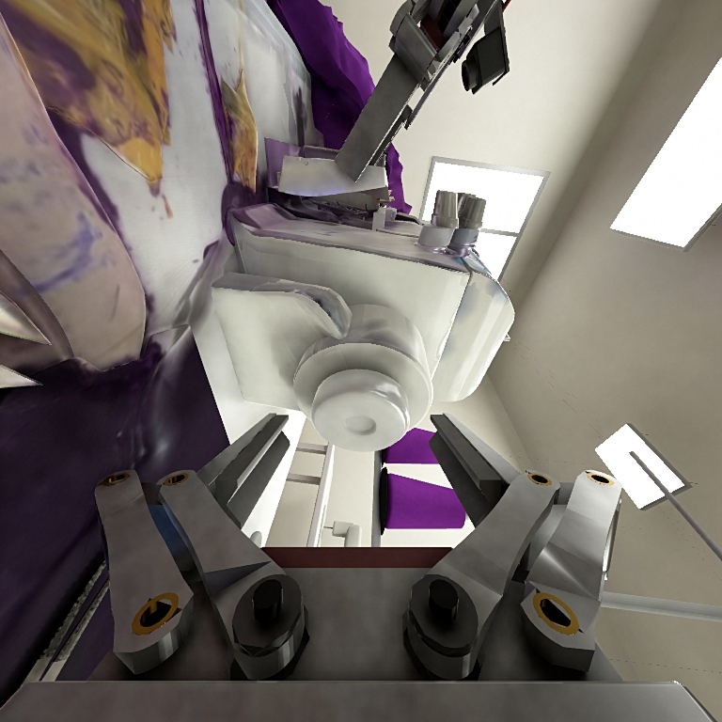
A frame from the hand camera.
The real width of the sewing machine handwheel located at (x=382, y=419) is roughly 6.1 cm.
